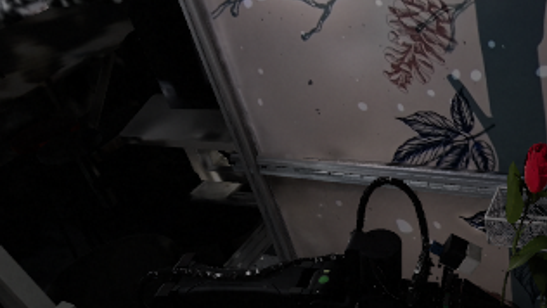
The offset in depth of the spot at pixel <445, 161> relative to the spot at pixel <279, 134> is -162 mm.
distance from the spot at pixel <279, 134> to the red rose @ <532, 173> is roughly 593 mm
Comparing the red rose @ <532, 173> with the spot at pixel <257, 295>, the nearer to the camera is the red rose @ <532, 173>.
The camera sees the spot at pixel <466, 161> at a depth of 966 mm.
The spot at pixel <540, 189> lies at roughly 625 mm from the camera.
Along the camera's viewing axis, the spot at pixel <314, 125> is 1102 mm out.
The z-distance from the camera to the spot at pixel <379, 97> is 999 mm.
